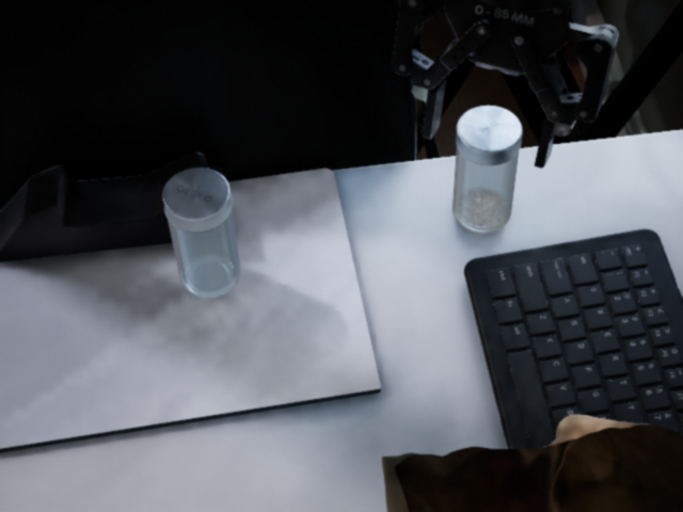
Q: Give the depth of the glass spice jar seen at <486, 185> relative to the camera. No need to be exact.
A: roughly 34 in
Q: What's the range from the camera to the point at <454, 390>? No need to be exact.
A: roughly 33 in
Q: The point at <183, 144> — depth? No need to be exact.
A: roughly 37 in
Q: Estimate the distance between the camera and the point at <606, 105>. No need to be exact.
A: roughly 56 in
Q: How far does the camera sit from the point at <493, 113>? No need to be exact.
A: roughly 34 in
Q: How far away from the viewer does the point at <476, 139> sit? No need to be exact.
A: roughly 34 in
